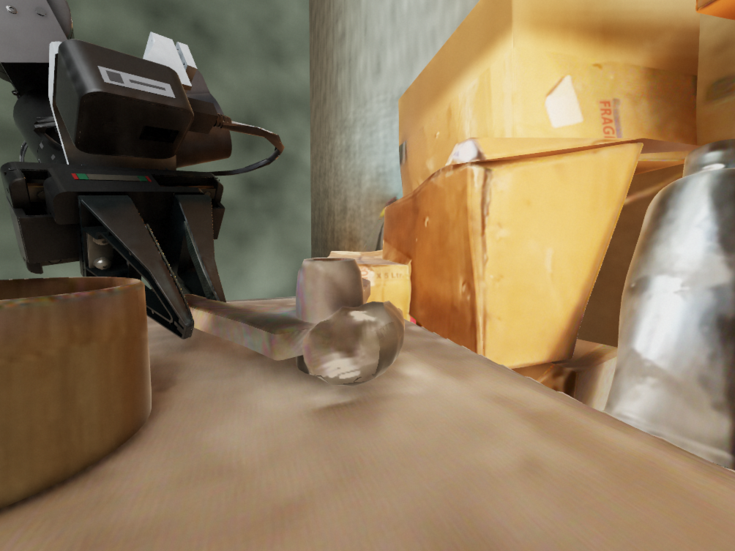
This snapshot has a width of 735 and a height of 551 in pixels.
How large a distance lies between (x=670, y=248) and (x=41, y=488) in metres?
0.67

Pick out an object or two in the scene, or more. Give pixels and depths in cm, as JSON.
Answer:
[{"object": "large brown carton", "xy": [469, 260], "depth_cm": 53.5}, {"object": "dark metal shift fork", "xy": [324, 343], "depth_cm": 10.4}]

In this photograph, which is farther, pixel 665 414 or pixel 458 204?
pixel 458 204

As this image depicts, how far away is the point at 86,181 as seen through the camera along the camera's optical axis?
148 millimetres

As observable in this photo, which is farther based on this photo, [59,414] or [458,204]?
[458,204]

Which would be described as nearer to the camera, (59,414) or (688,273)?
(59,414)

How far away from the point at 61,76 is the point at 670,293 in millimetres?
662

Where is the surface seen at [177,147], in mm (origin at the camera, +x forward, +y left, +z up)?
(156, 103, 69)

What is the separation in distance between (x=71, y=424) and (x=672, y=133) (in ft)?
3.06

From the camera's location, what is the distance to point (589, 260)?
517 millimetres

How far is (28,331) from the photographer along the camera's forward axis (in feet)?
0.21

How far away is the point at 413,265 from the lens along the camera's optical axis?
2.669 feet

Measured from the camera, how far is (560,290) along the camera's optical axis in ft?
1.73

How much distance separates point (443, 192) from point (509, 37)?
32.0 centimetres

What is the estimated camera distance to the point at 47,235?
5.94 inches

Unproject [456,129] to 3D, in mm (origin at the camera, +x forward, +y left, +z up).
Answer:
(730, -228, 372)

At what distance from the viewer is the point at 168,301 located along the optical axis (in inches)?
5.92

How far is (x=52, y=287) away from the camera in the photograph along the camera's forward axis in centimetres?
10.3
